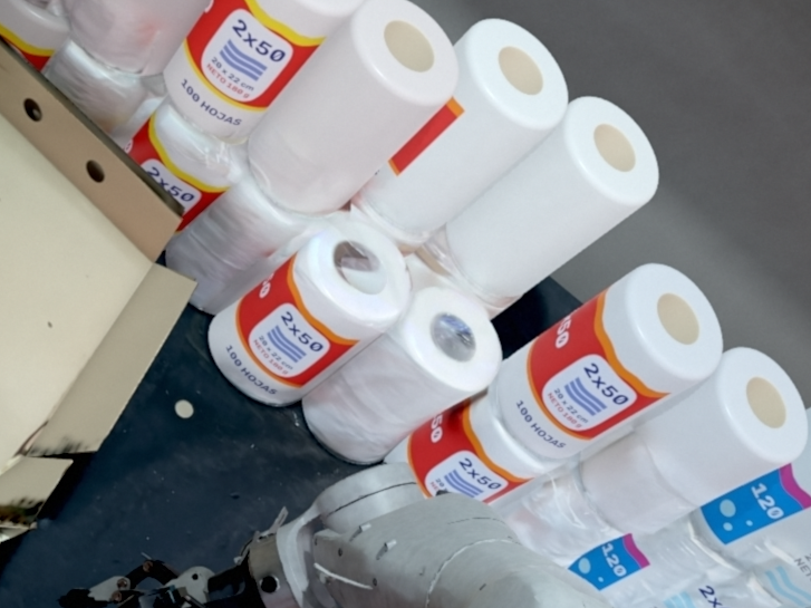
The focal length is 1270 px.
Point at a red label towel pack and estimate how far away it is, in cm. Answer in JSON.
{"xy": [659, 354], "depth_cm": 103.0}
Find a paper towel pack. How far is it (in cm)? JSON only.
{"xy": [567, 191], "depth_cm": 109.1}
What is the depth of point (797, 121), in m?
1.31
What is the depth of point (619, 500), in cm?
116.2
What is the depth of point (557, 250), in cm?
115.0
